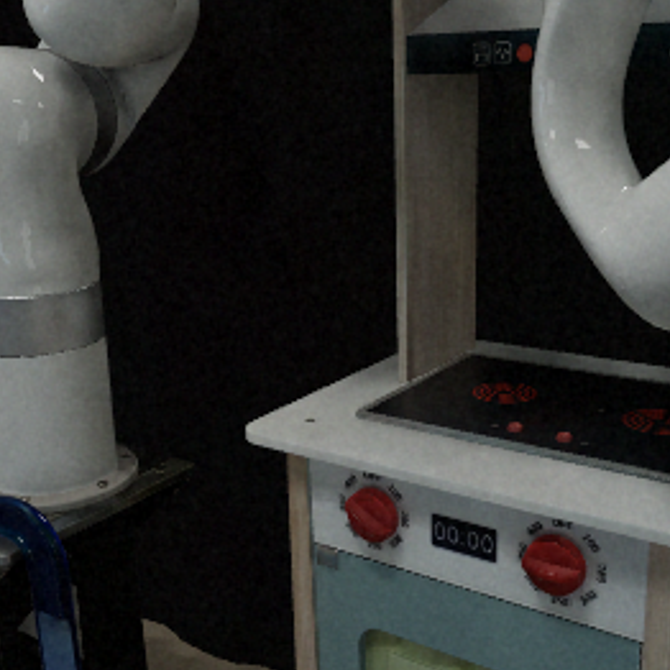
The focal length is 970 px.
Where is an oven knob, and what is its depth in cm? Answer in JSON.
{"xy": [364, 505], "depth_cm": 67.4}
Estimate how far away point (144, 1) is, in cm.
60.6
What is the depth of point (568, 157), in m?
0.474
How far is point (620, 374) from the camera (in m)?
0.802
